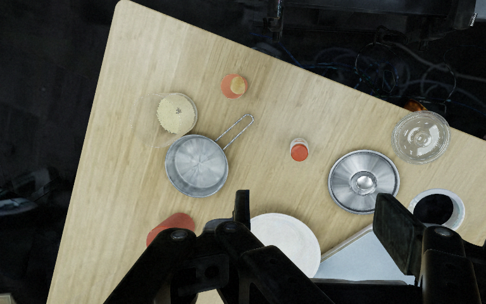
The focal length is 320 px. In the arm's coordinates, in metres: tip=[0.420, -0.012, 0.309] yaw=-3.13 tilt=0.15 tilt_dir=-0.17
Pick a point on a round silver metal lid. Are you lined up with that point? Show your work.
Round silver metal lid: pixel (348, 172)
Going straight down, the gripper lands at: (302, 113)
Offset right in the picture ≈ 0.086 m
Offset up in the picture ≈ -0.099 m
Picture right, in the arm's axes = (cos(yaw), sin(yaw)) = (cos(-3.13), sin(-3.13)) = (-1.000, -0.012)
Picture up, in the arm's axes = (-sin(yaw), cos(yaw)) = (0.012, -1.000)
Move = offset right × picture right + offset up × picture up = 0.086 × (-1.000, -0.012) + (-0.099) × (0.012, -1.000) = (-0.087, 0.098) m
Goal = tip + move = (0.420, -0.012) + (-0.087, 0.098) = (0.333, 0.086) m
Length of the move = √((-0.087)² + 0.098²) = 0.131 m
Lined up (within 0.02 m)? 0.131 ≥ 0.02, so no
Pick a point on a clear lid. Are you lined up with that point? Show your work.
Clear lid: pixel (415, 136)
Going straight down, the gripper lands at: (302, 113)
Offset right in the picture ≈ 0.179 m
Offset up in the picture ≈ -0.027 m
Picture right, in the arm's axes = (cos(yaw), sin(yaw)) = (cos(-3.13), sin(-3.13)) = (-1.000, -0.012)
Picture up, in the arm's axes = (-sin(yaw), cos(yaw)) = (0.012, -1.000)
Move = offset right × picture right + offset up × picture up = 0.179 × (-1.000, -0.012) + (-0.027) × (0.012, -1.000) = (-0.179, 0.025) m
Goal = tip + move = (0.420, -0.012) + (-0.179, 0.025) = (0.241, 0.013) m
Length of the move = √((-0.179)² + 0.025²) = 0.181 m
Lined up (within 0.02 m)? 0.181 ≥ 0.02, so no
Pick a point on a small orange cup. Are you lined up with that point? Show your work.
Small orange cup: pixel (224, 85)
Going straight down, the gripper lands at: (302, 113)
Offset right in the picture ≈ -0.131 m
Offset up in the picture ≈ 0.047 m
Picture right, in the arm's axes = (cos(yaw), sin(yaw)) = (cos(-3.13), sin(-3.13)) = (-1.000, -0.012)
Picture up, in the arm's axes = (-sin(yaw), cos(yaw)) = (0.012, -1.000)
Move = offset right × picture right + offset up × picture up = -0.131 × (-1.000, -0.012) + 0.047 × (0.012, -1.000) = (0.132, -0.045) m
Goal = tip + move = (0.420, -0.012) + (0.132, -0.045) = (0.552, -0.057) m
Length of the move = √(0.132² + (-0.045)²) = 0.139 m
Lined up (within 0.02 m)? 0.139 ≥ 0.02, so no
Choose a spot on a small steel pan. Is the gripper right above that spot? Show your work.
Small steel pan: pixel (201, 155)
Going straight down, the gripper lands at: (302, 113)
Offset right in the picture ≈ -0.183 m
Offset up in the picture ≈ -0.087 m
Picture right, in the arm's axes = (cos(yaw), sin(yaw)) = (cos(-3.13), sin(-3.13)) = (-1.000, -0.012)
Picture up, in the arm's axes = (-sin(yaw), cos(yaw)) = (0.012, -1.000)
Move = offset right × picture right + offset up × picture up = -0.183 × (-1.000, -0.012) + (-0.087) × (0.012, -1.000) = (0.182, 0.089) m
Goal = tip + move = (0.420, -0.012) + (0.182, 0.089) = (0.602, 0.077) m
Length of the move = √(0.182² + 0.089²) = 0.203 m
Lined up (within 0.02 m)? 0.203 ≥ 0.02, so no
